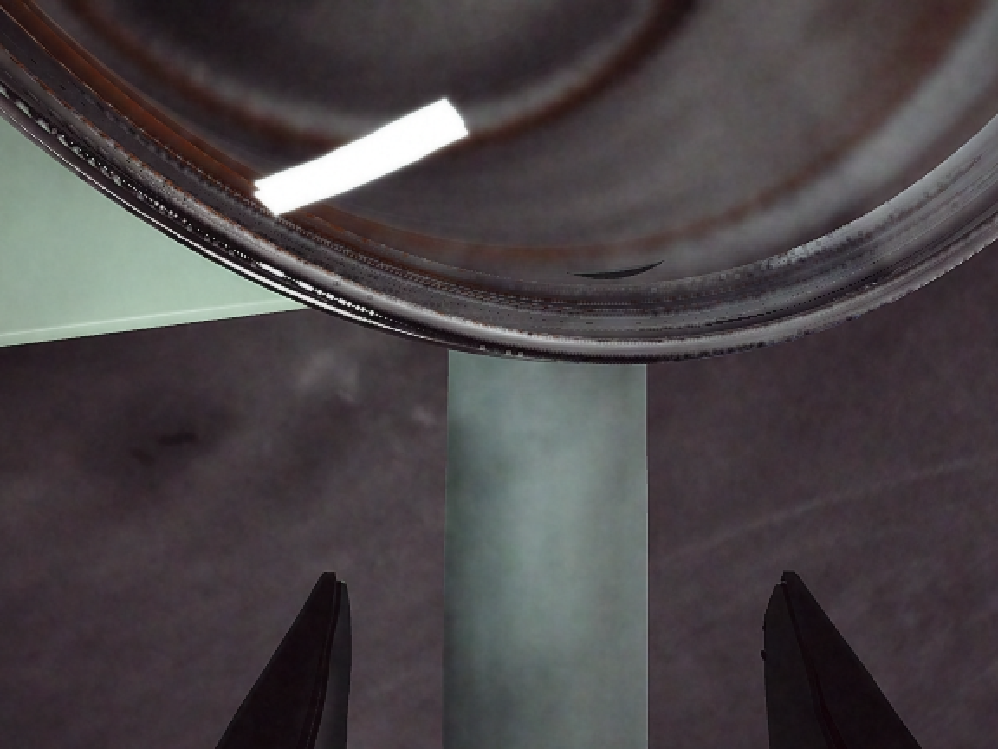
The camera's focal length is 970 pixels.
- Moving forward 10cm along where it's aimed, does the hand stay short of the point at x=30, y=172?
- Nope.
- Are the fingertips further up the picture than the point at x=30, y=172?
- Nope.
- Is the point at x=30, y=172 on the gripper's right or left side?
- Left.
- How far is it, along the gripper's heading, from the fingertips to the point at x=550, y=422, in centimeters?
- 1.8cm.
